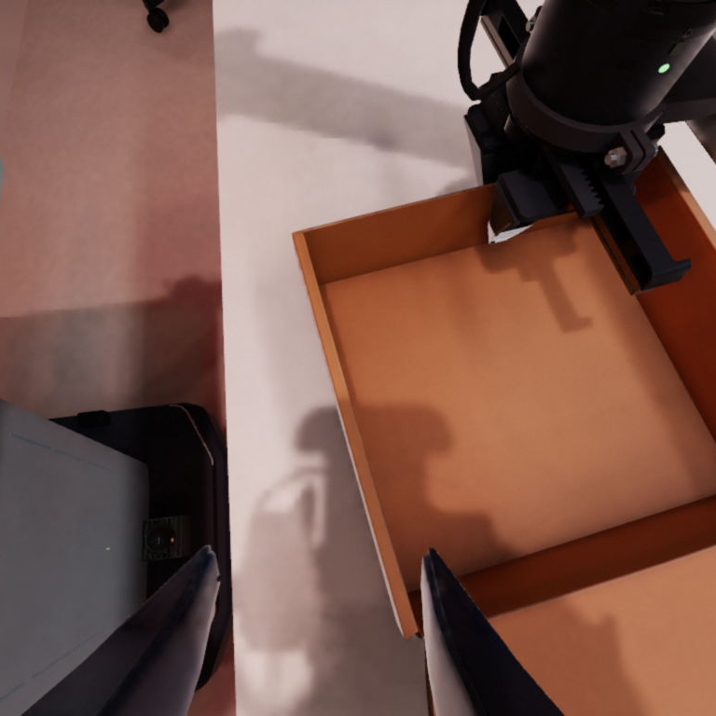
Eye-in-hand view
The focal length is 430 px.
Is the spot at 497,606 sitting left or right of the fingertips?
To reach the spot at 497,606, the hand has to go right.
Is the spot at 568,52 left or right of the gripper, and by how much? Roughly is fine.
Measured left/right from the fingertips, the spot at 568,52 sits 3 in right.
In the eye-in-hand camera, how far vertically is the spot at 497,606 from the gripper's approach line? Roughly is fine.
In the tool frame, the up-or-down offset from the tool line to the spot at 497,606 is 3 in down.
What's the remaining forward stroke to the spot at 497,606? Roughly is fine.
Looking down the gripper's axis, the fingertips are behind the spot at 497,606 by 2 in.
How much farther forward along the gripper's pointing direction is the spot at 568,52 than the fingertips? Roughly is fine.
The forward distance from the fingertips along the tool axis to the spot at 568,52 is 4 in.
